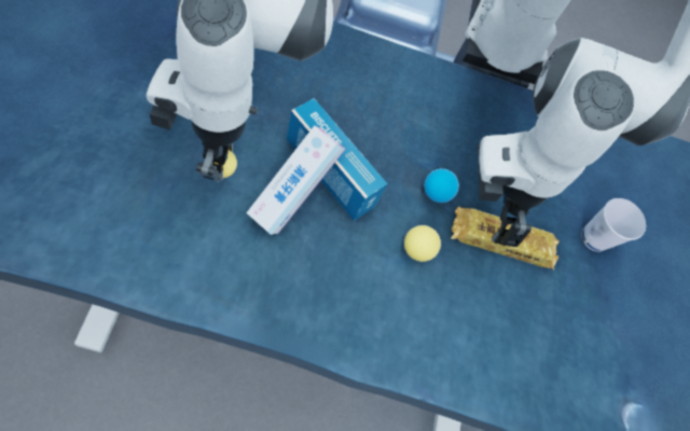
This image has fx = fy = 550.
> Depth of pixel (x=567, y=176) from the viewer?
about 70.7 centimeters
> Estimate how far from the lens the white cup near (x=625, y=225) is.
about 102.6 centimeters
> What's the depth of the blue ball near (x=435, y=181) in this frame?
about 98.3 centimeters
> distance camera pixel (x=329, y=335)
about 88.4 centimeters
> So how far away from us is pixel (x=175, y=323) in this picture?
about 85.3 centimeters
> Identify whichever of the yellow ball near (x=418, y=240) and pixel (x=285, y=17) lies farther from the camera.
the yellow ball near (x=418, y=240)
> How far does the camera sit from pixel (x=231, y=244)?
about 91.7 centimeters
